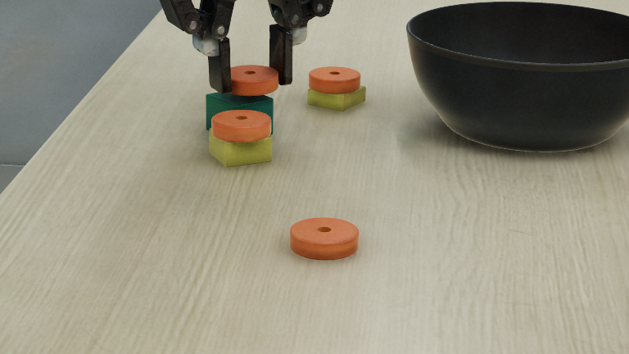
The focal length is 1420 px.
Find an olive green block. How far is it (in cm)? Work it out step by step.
Pixel: (328, 100)
Endpoints: (307, 101), (365, 97)
Size in the image = √((365 - 307)² + (101 - 97)²) = 58 px
Actual size ≈ 4.2 cm
Depth = focal length · actual size / size in the image = 1420 · 4.2 / 58 = 102.8 cm
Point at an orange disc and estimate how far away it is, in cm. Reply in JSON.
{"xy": [264, 81], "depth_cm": 90.9}
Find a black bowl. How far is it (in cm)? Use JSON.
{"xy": [525, 75], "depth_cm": 86.3}
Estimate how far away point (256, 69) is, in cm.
93.0
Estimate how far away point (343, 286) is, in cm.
71.0
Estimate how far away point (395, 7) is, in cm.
129.1
